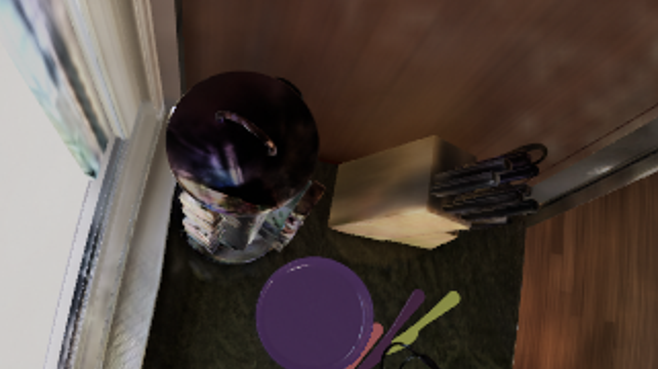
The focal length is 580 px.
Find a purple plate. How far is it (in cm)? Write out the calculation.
Location: (298, 312)
Edge pixels: (256, 316), (373, 316)
Apparent size = 373 - 256 = 117 px
True size ≈ 18.5 cm
Distance = focal length × true size / apparent size = 580 × 18.5 / 117 = 91.7 cm
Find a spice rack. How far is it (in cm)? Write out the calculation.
Location: (247, 134)
Edge pixels: (166, 131), (296, 196)
Apparent size = √((296 - 166)² + (196 - 131)²) = 145 px
True size ≈ 15.3 cm
Distance = focal length × true size / apparent size = 580 × 15.3 / 145 = 61.2 cm
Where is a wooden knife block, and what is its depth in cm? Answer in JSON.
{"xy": [410, 218], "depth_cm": 77.8}
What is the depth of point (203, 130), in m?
0.59
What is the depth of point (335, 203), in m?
0.92
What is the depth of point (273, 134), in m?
0.60
